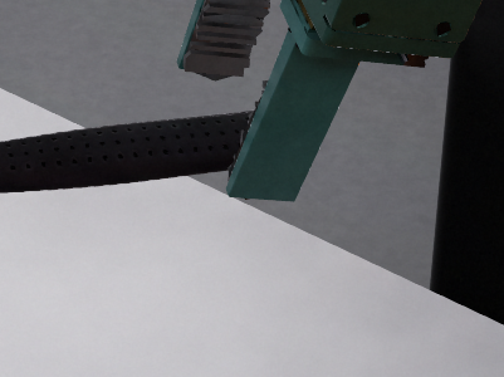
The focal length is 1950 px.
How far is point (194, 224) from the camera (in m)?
0.967
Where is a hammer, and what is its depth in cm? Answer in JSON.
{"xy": [219, 137], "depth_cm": 71.6}
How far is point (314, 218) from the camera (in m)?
2.202
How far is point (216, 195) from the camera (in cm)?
98.6
